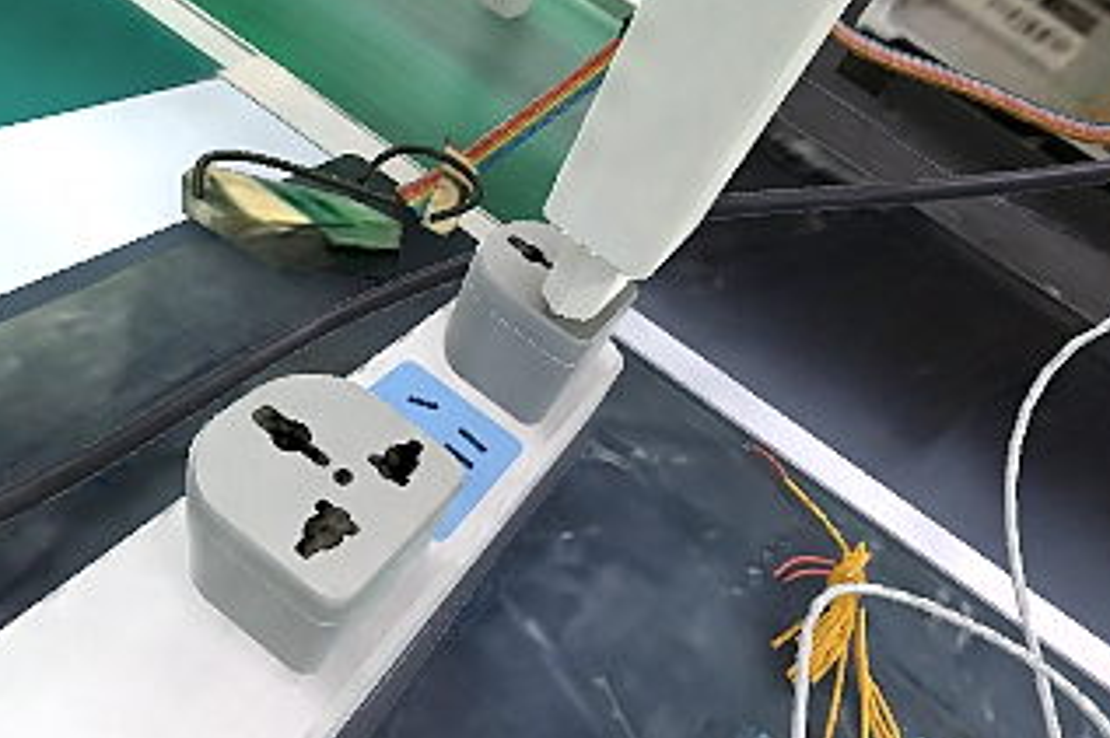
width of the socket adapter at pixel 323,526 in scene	4.2 cm
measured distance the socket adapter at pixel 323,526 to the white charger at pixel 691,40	9.1 cm
